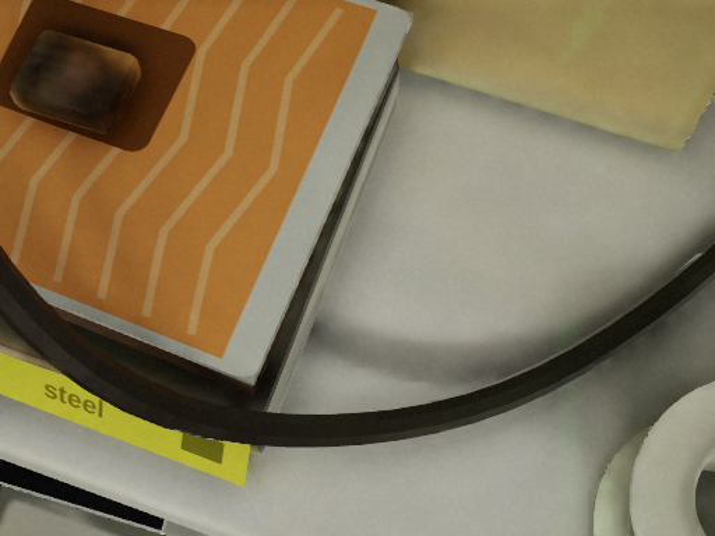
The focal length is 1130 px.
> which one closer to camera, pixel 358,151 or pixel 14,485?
pixel 358,151
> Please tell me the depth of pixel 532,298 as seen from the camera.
9.4 inches
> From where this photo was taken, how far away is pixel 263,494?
8.8 inches
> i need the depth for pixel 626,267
9.5 inches
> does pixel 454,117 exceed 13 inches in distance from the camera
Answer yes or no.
no
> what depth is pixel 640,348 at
9.2 inches
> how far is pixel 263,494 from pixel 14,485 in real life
6.6 inches
